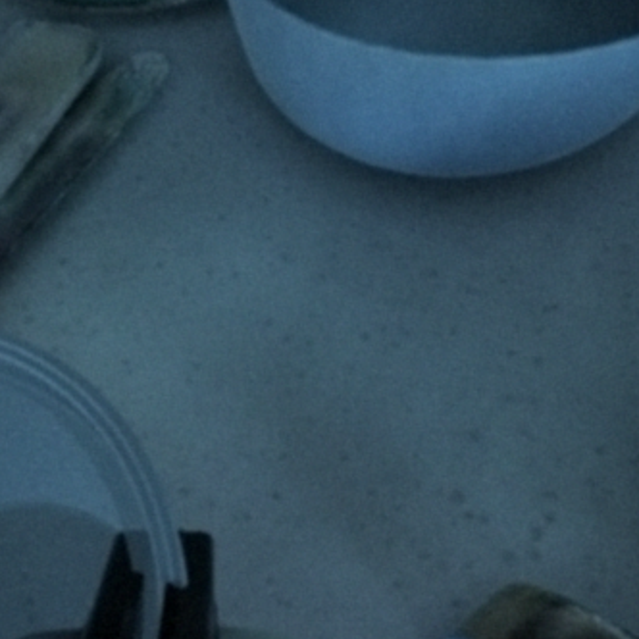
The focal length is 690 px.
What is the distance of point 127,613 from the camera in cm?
8.5

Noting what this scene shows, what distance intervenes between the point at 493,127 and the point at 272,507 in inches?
5.07

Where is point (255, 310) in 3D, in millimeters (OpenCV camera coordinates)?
(-24, -2, 235)

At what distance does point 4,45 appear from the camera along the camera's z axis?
29.6 cm

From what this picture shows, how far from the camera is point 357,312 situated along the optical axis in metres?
0.235

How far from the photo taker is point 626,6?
302 millimetres

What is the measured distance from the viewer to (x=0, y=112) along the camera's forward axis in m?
0.261

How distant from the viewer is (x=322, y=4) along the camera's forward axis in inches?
12.33

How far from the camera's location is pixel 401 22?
307mm

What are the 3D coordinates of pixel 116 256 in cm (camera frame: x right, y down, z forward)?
(-7.5, -2.2, 24.6)

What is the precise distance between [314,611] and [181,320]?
0.342 feet

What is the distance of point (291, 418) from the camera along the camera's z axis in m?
0.214

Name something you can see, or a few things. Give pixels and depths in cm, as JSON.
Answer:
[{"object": "scraper", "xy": [10, 85], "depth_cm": 27.7}]

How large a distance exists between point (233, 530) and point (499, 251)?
129 mm
